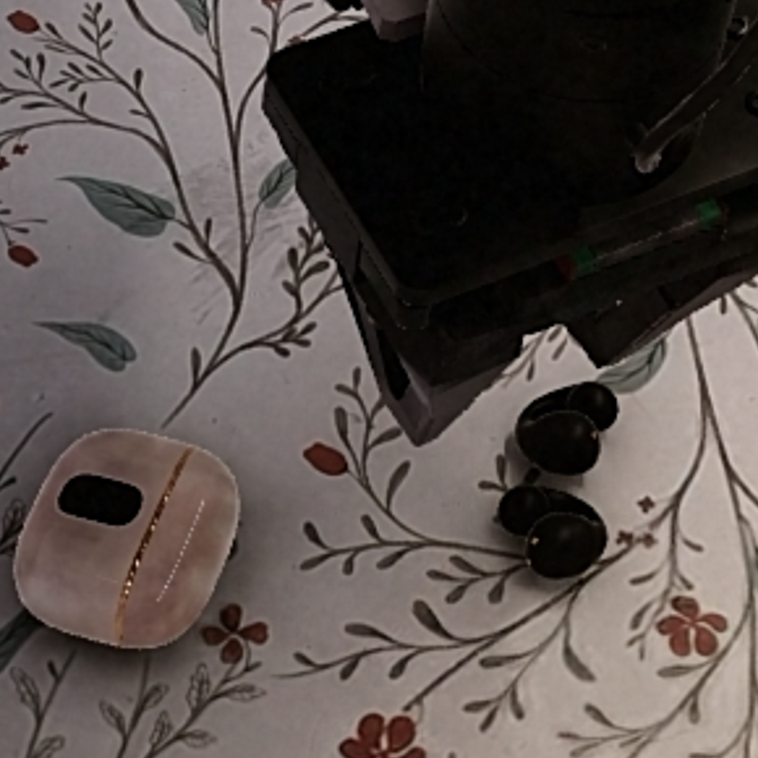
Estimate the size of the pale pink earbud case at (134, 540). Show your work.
Physical span ≈ 4.5 cm
Edges: (36, 501), (219, 574)
Apparent span = sqrt((219 - 36)^2 + (574 - 501)^2) = 197 px
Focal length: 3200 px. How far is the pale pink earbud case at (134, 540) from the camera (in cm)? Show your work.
Depth = focal length * physical span / apparent span = 3200 * 4.5 / 197 = 73.1 cm
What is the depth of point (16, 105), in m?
0.84
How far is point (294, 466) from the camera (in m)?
0.76
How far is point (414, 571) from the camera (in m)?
0.74
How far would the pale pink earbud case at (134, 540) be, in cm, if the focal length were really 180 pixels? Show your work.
Depth = focal length * physical span / apparent span = 180 * 4.5 / 197 = 4.1 cm
